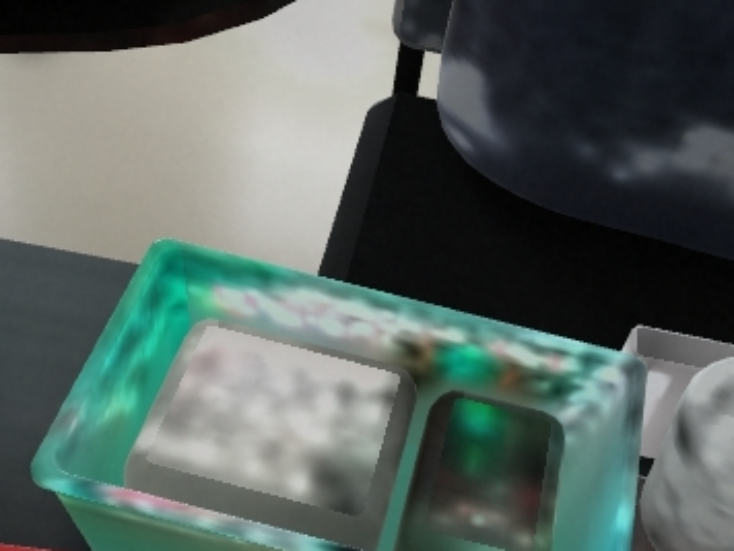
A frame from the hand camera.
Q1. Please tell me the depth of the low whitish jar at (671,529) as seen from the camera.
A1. That's 29.0 cm.

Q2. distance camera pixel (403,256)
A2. Roughly 76.1 cm from the viewpoint.

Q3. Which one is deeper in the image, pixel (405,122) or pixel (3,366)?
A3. Looks like pixel (405,122).

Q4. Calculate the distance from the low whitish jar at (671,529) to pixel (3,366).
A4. Just about 21.4 cm.

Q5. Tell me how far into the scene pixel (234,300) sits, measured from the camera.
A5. I'd estimate 32.8 cm.

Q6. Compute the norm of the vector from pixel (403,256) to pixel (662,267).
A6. About 19.4 cm, straight-line.

